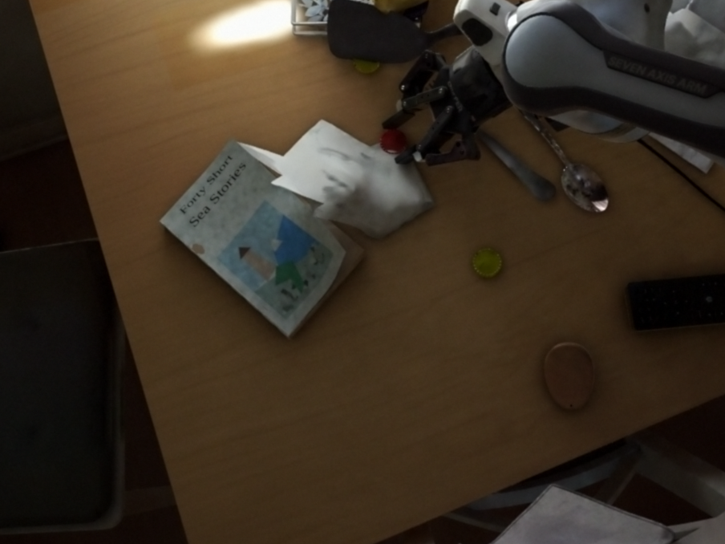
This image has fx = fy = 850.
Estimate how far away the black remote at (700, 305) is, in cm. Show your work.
Actual size ≈ 5.5 cm
Edge pixels: (697, 276), (702, 325)
Size in the image = √((702 - 697)² + (325 - 276)²) = 49 px
Depth = focal length × actual size / size in the image = 850 × 5.5 / 49 = 95.4 cm
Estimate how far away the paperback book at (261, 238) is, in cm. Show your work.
Actual size ≈ 20.3 cm
Edge pixels: (195, 181), (328, 296)
Size in the image = √((328 - 195)² + (296 - 181)²) = 176 px
Depth = focal length × actual size / size in the image = 850 × 20.3 / 176 = 98.0 cm
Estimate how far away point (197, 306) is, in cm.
94.5
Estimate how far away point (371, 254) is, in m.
0.968
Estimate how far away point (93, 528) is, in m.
1.147
